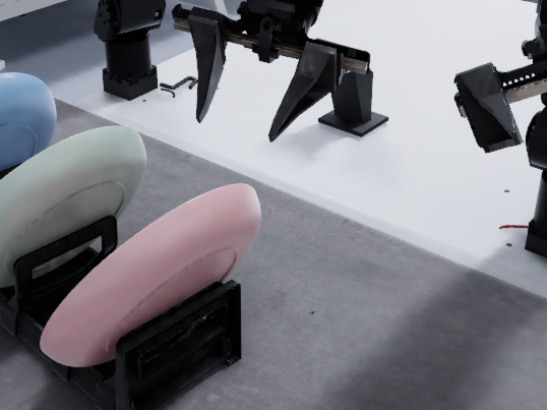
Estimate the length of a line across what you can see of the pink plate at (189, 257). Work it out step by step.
Actual size: about 18.5 cm
Opposite edges: (45, 354), (259, 201)
Size in the image = sqrt((259 - 45)^2 + (354 - 201)^2) = 263 px
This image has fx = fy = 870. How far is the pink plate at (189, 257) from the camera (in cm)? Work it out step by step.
Depth = focal length * actual size / size in the image = 870 * 18.5 / 263 = 61.2 cm
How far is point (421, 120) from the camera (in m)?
1.077
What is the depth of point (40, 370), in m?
0.704
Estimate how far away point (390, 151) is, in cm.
101.3
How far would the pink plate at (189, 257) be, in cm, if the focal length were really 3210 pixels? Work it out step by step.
Depth = focal length * actual size / size in the image = 3210 * 18.5 / 263 = 225.8 cm
